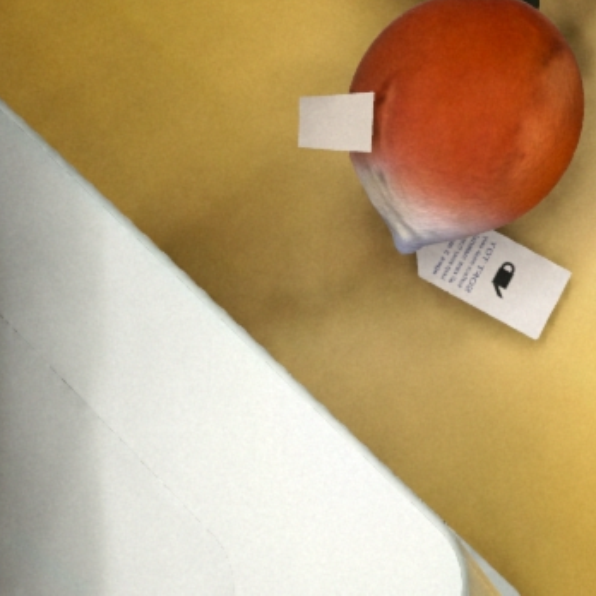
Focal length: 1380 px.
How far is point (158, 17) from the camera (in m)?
0.51
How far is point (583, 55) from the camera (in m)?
0.48
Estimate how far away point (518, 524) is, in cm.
43.1
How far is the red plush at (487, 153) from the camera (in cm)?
43.1
